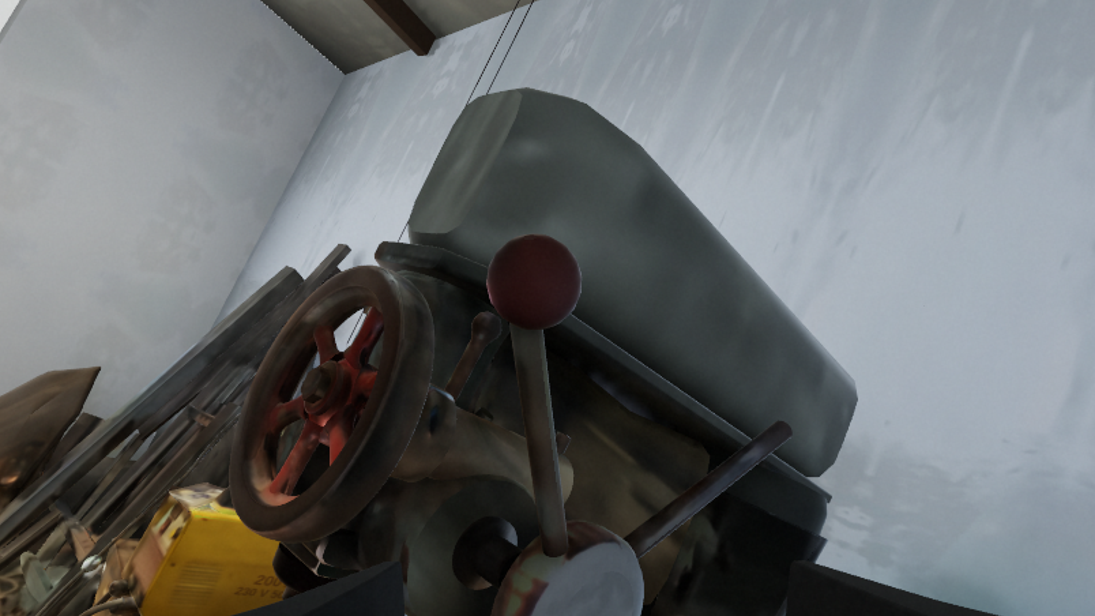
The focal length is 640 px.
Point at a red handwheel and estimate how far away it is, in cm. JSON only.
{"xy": [369, 425], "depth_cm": 26.0}
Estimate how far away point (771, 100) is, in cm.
134.1
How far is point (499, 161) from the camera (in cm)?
41.5
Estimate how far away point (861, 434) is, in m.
0.95
